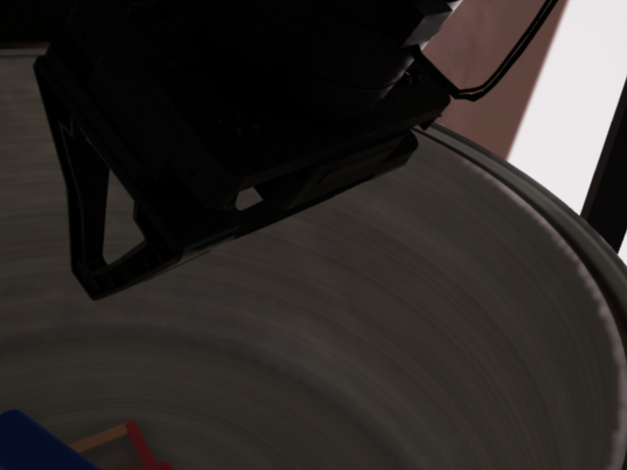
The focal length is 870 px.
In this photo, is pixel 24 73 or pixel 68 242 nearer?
pixel 24 73

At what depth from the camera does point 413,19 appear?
194 millimetres

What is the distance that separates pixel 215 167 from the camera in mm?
200

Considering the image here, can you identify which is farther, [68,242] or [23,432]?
[68,242]

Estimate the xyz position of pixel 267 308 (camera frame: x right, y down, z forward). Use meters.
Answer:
(-0.029, 0.047, 0.558)

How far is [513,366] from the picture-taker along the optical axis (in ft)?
1.364

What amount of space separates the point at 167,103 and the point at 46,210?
13.46 inches

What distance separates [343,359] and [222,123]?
34.9cm

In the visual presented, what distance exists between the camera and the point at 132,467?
18.60 inches

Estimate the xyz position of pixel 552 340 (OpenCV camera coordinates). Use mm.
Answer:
(105, 47, 378)

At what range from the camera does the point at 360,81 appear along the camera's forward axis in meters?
0.217

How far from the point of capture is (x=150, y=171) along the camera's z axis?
0.704ft

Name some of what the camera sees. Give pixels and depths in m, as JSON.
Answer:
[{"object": "blue handled screwdriver", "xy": [40, 464], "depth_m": 0.425}]

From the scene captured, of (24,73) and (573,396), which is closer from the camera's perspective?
(573,396)

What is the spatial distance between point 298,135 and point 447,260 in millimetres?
253

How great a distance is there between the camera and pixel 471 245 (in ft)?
1.445

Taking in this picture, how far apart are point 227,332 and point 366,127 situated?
0.346 m

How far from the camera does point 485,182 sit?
16.65 inches
